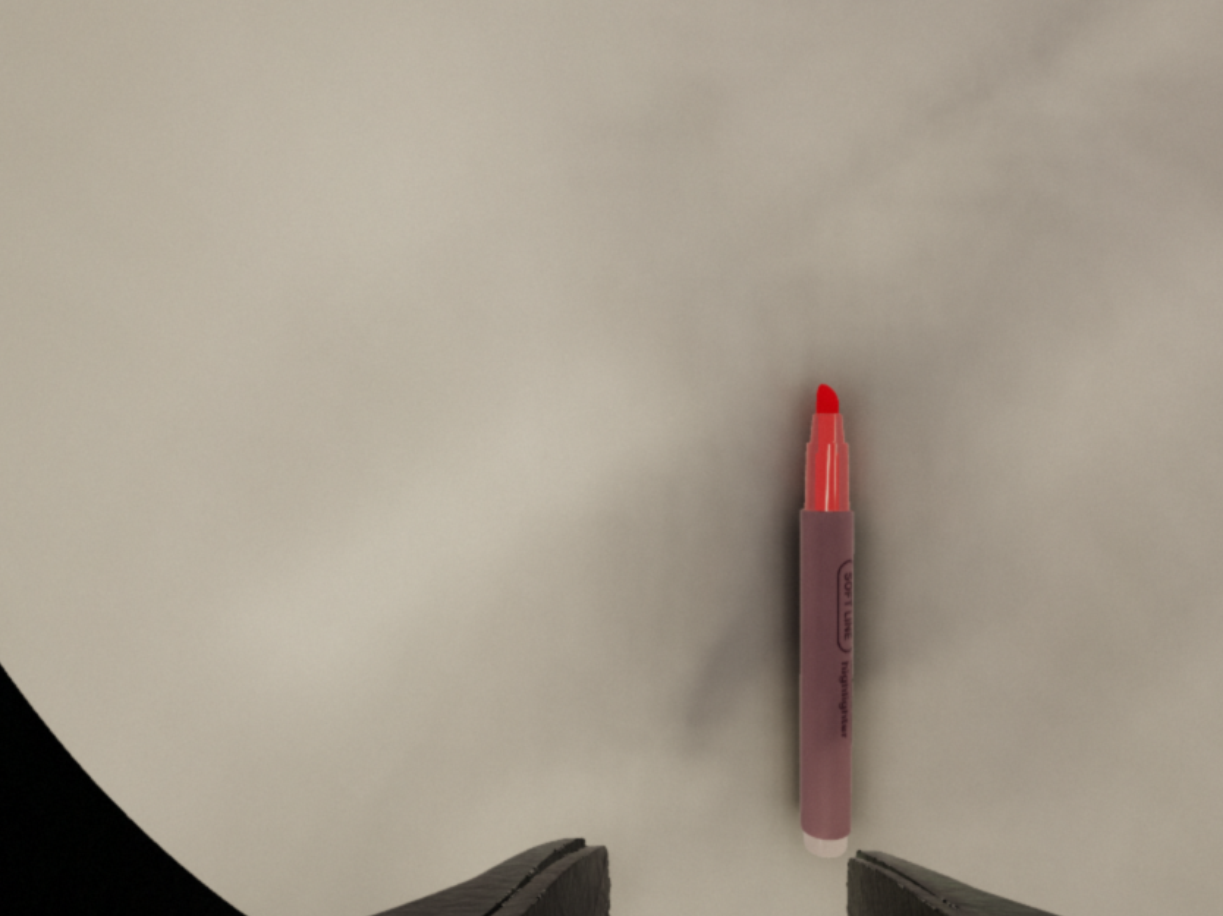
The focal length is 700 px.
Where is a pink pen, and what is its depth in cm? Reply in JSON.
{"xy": [832, 830], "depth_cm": 14.9}
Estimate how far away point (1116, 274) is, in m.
0.17
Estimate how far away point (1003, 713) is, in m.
0.16
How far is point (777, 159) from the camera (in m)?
0.16
